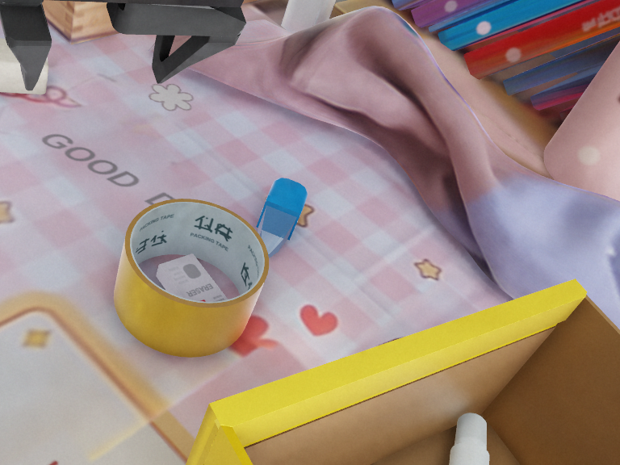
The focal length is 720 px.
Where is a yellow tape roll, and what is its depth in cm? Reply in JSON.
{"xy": [146, 307], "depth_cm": 38.6}
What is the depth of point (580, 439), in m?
0.383
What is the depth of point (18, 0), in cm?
34.1
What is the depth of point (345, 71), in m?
0.577
